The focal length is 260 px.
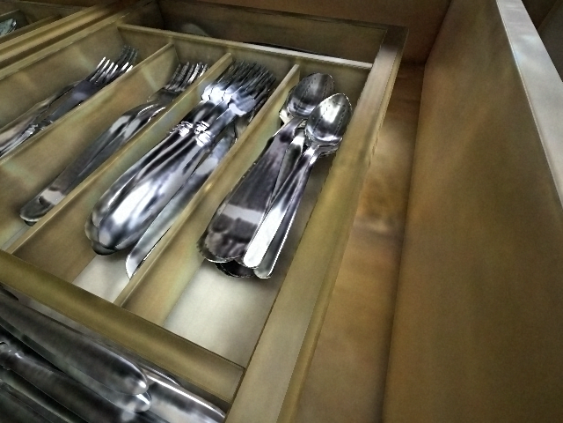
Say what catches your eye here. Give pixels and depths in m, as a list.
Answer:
- spoon [239, 213]: 0.155 m
- fork [160, 188]: 0.156 m

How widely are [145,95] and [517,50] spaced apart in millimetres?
268

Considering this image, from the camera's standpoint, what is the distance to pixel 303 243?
4.40 inches

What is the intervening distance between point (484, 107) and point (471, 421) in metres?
0.121

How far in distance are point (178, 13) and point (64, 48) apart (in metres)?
0.132

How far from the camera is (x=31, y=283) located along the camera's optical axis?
0.347 ft

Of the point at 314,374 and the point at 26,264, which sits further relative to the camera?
the point at 314,374

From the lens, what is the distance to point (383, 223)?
0.196 m

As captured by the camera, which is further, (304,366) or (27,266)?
(27,266)

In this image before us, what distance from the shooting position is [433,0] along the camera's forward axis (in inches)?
11.72

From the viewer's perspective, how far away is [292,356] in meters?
0.087

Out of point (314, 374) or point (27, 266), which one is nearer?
point (27, 266)

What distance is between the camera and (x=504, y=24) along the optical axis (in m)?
0.124

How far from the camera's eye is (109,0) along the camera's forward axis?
0.297 m

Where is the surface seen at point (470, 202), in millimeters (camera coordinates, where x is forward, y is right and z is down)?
(103, 75, -4)

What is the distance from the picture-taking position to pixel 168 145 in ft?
0.572

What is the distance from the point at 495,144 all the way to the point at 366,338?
0.377 feet

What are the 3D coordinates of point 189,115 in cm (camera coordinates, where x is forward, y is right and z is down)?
(19.4, -6.9, -7.1)
